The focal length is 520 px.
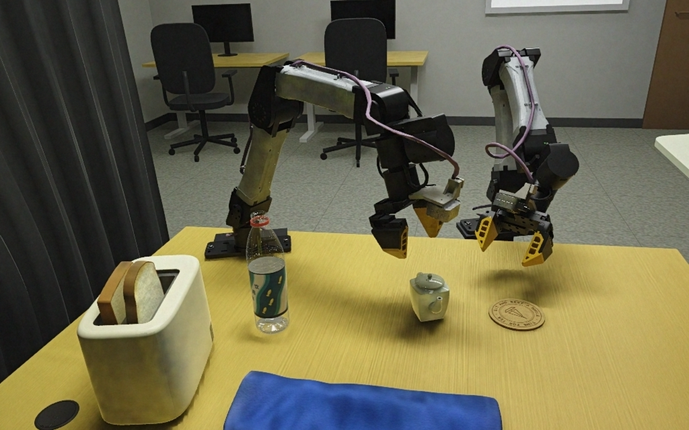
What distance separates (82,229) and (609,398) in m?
1.385

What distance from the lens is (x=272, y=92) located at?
939mm

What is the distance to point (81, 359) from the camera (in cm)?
88.5

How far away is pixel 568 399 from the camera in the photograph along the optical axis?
743 mm

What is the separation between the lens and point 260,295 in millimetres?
887

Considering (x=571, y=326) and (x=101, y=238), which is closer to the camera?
(x=571, y=326)

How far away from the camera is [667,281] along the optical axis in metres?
1.011

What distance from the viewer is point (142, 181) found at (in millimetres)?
1684

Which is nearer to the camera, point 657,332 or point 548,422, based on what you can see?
point 548,422

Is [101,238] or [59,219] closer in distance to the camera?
[59,219]

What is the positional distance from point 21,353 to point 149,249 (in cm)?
53.8

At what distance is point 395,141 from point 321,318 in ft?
1.170

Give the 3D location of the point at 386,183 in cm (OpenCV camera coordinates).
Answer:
(7.1, -5.4, 86.9)

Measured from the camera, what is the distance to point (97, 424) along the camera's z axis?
0.747 m

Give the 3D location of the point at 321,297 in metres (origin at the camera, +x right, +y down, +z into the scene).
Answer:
(-0.045, 0.163, 1.023)

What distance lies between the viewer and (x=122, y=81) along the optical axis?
159.6cm

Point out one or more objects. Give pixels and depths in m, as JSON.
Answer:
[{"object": "white square teapot", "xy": [431, 306], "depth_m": 0.899}, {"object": "round coaster", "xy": [518, 313], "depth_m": 0.931}, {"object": "teapot lid", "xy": [430, 278], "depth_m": 0.917}, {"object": "white toaster", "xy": [142, 389], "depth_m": 0.701}, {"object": "water bottle", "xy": [274, 302], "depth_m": 0.892}]

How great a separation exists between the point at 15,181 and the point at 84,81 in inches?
13.03
